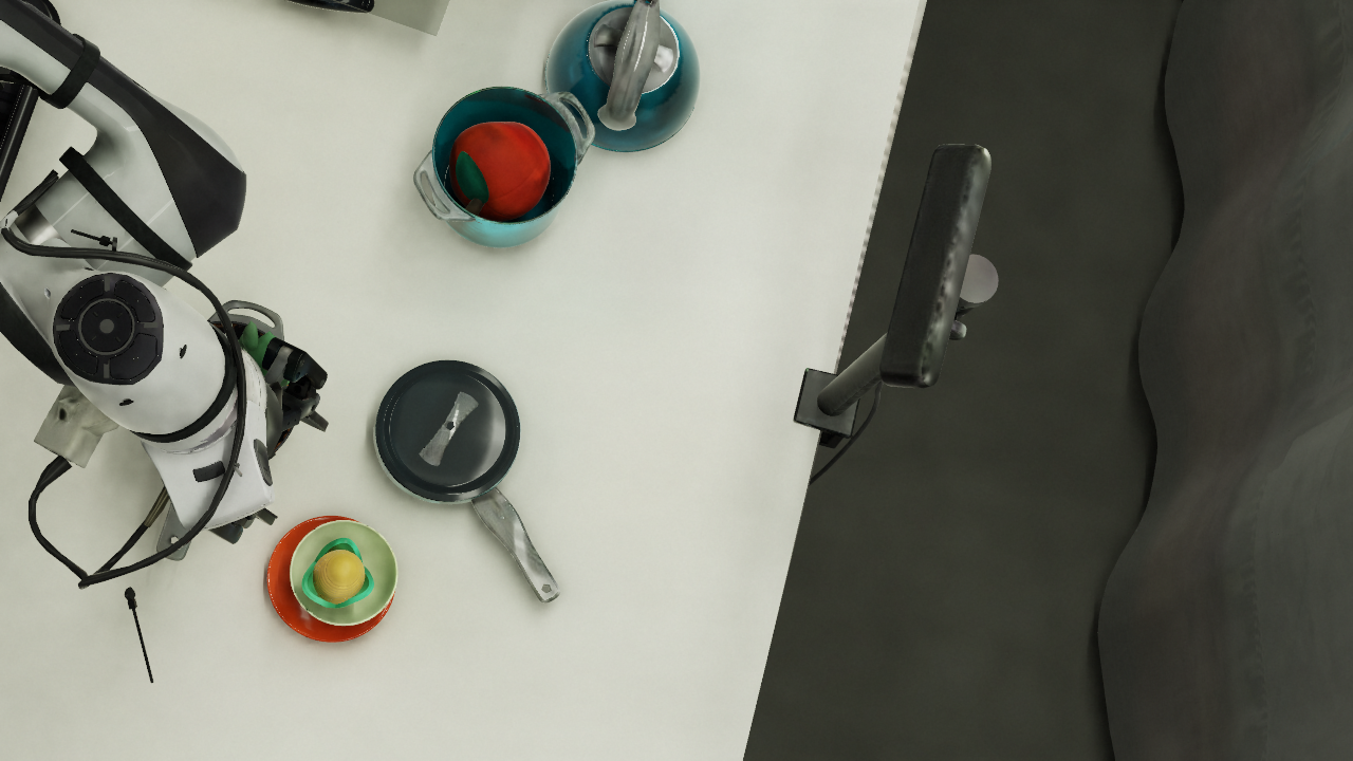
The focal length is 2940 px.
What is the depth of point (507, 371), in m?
2.339
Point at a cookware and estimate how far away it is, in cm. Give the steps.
Location: (425, 424)
Edges: (375, 431), (521, 431)
Apparent size = 521 - 375 = 146 px
Real size ≈ 11.3 cm
Depth = focal length × real size / apparent size = 2940 × 11.3 / 146 = 227.5 cm
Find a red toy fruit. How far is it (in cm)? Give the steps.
Location: (501, 160)
Edges: (449, 171), (550, 171)
Apparent size = 550 - 449 = 101 px
Real size ≈ 8.0 cm
Depth = focal length × real size / apparent size = 2940 × 8.0 / 101 = 232.9 cm
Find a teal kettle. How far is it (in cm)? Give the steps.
Location: (664, 108)
Edges: (576, 14), (677, 132)
Apparent size = √((677 - 576)² + (132 - 14)²) = 155 px
Real size ≈ 12.5 cm
Depth = focal length × real size / apparent size = 2940 × 12.5 / 155 = 237.1 cm
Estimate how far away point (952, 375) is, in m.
3.196
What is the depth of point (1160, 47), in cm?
332.8
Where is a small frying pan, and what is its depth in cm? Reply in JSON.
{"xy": [517, 540], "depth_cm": 228.0}
